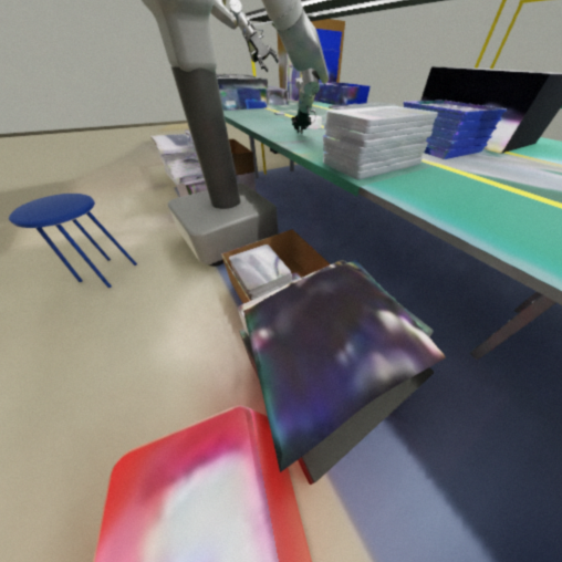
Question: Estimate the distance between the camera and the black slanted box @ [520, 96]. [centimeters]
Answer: 68.8 centimeters

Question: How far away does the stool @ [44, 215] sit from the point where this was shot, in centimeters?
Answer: 100.4 centimeters

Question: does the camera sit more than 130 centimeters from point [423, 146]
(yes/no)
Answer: no

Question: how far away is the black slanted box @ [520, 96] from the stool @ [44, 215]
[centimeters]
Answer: 192.5 centimeters

